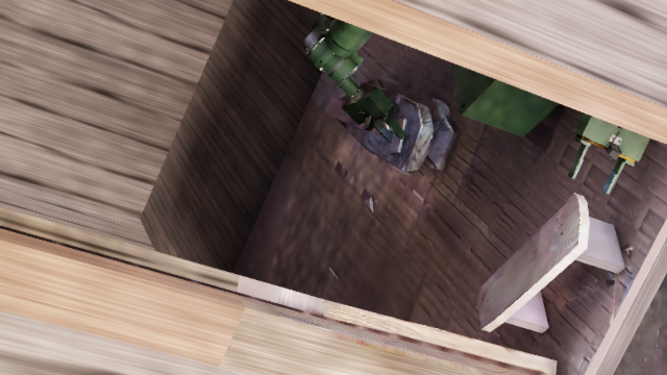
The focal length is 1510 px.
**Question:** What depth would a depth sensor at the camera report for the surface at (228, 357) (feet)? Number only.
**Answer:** 9.9

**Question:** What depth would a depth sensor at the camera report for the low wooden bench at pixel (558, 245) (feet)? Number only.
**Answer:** 10.9

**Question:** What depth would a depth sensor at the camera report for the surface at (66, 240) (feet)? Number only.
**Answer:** 9.5

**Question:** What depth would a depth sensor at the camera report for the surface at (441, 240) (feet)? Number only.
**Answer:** 13.4

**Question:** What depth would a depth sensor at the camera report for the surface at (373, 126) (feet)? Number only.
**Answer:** 13.6

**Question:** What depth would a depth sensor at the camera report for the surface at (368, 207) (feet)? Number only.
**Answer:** 14.8

